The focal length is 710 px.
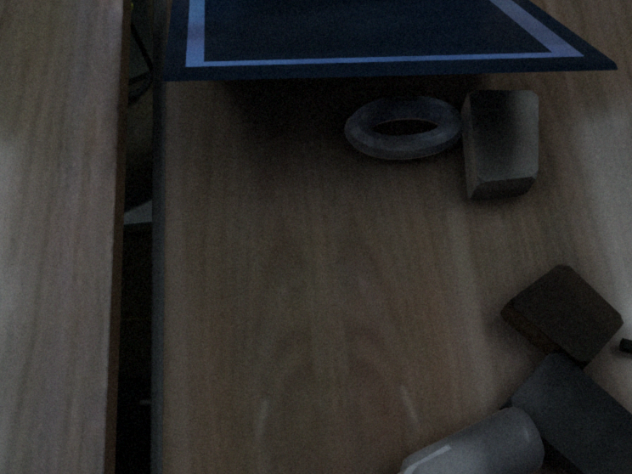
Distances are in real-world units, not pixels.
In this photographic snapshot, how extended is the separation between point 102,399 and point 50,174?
5.76 inches

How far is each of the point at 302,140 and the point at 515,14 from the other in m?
0.170

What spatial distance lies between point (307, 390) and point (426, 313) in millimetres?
89

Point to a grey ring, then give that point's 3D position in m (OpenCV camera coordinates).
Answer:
(445, 129), at (0.089, -0.074, 0.483)

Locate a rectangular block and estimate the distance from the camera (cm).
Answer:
(494,171), 45.7 cm

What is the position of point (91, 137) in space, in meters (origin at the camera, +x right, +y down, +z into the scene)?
(-0.143, -0.064, 0.455)

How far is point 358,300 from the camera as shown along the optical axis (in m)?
0.453

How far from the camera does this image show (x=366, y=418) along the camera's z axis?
42.3 centimetres

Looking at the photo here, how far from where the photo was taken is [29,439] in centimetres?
38.0

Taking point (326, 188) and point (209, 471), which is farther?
point (326, 188)

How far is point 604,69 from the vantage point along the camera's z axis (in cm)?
39.5

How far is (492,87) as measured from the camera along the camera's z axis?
0.520 m

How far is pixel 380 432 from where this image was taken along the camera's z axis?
42.0cm

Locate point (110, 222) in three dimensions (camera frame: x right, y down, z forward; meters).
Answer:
(-0.124, -0.009, 0.431)

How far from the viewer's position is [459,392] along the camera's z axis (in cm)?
43.0

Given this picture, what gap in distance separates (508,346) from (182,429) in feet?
0.674

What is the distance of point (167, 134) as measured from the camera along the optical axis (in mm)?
500

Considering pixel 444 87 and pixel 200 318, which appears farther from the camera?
pixel 444 87

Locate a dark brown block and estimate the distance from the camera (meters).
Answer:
(554,324), 0.421 meters

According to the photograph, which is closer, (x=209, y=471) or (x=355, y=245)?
(x=209, y=471)
